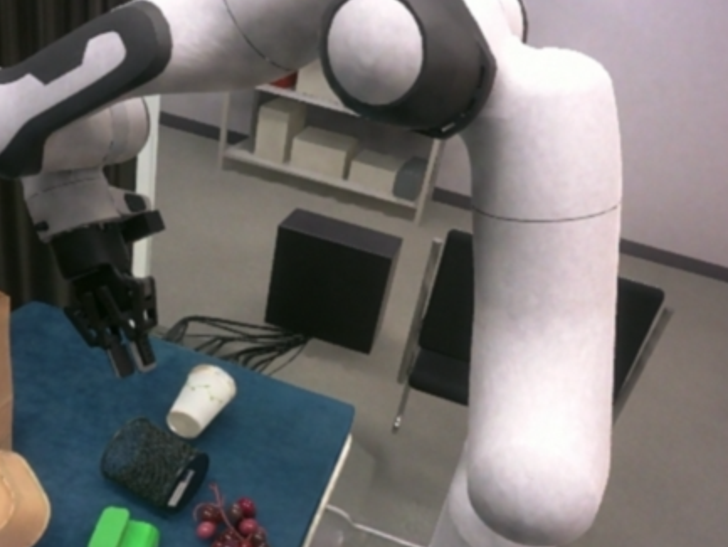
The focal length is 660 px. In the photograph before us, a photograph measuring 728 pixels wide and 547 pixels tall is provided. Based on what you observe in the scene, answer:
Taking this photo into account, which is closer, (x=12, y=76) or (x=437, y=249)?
(x=12, y=76)

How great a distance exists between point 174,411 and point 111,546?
23.3 cm

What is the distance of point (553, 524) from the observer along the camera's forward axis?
0.46 metres

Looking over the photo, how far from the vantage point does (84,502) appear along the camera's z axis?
810 millimetres

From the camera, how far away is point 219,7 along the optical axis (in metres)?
0.51

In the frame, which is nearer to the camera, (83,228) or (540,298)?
(540,298)

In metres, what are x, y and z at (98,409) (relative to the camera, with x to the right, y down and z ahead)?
(-0.383, 0.197, 0.953)

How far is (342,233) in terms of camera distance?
2.40 metres

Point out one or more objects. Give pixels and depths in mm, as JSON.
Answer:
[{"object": "black mesh pen cup", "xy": [185, 475], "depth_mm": 797}, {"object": "white cup", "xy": [207, 392], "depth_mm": 942}, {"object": "dark red grapes", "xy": [229, 536], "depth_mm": 761}]

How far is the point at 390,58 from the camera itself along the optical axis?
1.312 feet

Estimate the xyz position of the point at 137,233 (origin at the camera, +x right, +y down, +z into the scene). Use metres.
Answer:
(-0.270, -0.048, 0.788)

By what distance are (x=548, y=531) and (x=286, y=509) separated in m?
0.48

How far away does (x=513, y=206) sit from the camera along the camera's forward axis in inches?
17.93

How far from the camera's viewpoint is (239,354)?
2297 millimetres

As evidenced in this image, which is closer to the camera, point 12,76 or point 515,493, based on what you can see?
point 515,493

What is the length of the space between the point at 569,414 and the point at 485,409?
0.204 feet

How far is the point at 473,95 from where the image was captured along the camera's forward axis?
0.42 m

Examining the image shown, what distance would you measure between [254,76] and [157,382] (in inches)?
24.73
